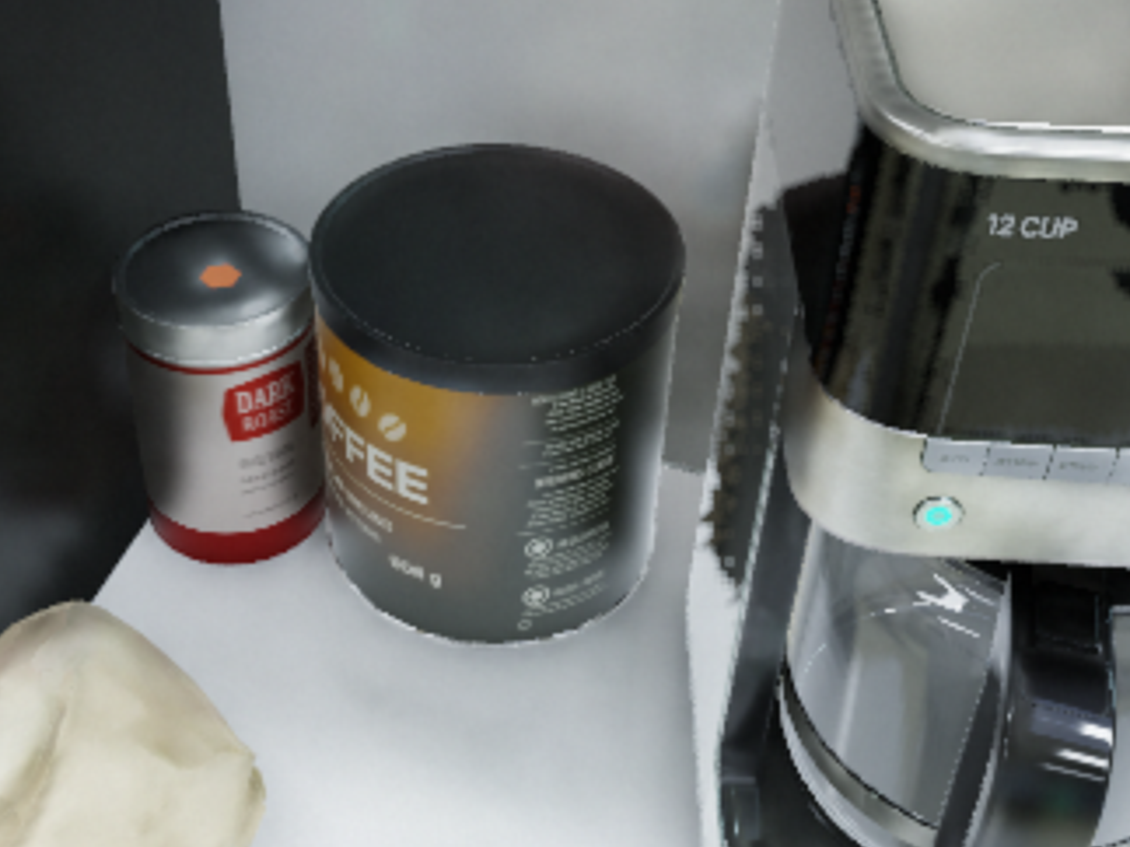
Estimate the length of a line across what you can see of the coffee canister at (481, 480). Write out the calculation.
Physical size ≈ 14.7 cm
Endpoints: (325, 478), (657, 484)
Size in pixels = √((657 − 325)² + (484 − 478)²) = 332 px
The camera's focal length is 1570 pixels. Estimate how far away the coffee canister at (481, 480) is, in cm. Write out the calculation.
Depth = focal length × physical size / size in pixels = 1570 × 14.7 / 332 = 69.5 cm
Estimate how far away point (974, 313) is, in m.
0.387
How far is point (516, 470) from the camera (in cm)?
63.5
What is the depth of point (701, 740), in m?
0.638
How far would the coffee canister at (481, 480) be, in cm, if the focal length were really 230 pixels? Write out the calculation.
Depth = focal length × physical size / size in pixels = 230 × 14.7 / 332 = 10.2 cm
